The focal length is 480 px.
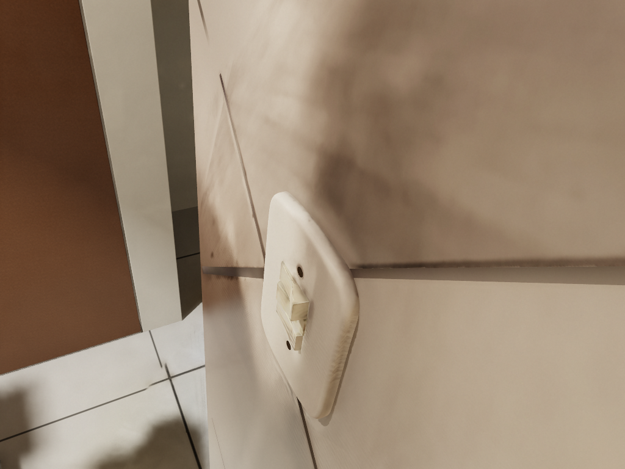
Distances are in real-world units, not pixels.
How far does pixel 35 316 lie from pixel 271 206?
1342mm

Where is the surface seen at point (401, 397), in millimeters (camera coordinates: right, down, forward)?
(37, 67, 200)

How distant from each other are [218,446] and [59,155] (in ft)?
2.513

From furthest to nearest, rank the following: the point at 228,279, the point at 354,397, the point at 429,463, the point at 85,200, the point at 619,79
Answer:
the point at 85,200 > the point at 228,279 > the point at 354,397 > the point at 429,463 > the point at 619,79

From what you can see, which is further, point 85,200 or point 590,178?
point 85,200

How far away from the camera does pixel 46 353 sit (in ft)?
4.783

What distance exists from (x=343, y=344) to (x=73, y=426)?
138.9cm

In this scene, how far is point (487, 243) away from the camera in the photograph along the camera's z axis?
13.8 centimetres

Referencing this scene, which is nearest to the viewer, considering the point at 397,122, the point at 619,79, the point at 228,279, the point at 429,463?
the point at 619,79

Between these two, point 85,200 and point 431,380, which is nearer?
point 431,380

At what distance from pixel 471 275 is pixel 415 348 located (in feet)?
0.159

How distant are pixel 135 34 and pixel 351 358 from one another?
98.8cm

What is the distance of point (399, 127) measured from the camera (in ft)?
0.527

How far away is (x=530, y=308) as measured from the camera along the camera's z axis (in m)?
0.129

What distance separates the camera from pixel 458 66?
0.433 ft

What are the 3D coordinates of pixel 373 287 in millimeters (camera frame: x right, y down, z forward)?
(25, 22, 200)

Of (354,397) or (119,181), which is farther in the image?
(119,181)

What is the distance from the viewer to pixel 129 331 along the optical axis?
156.6 centimetres

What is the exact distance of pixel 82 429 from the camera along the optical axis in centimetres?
134.0

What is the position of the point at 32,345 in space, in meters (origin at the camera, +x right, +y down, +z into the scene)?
(-0.815, 0.322, 1.410)

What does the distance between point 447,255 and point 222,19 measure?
207mm

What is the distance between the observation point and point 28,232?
1.179m

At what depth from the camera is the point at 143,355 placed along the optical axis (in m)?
1.537
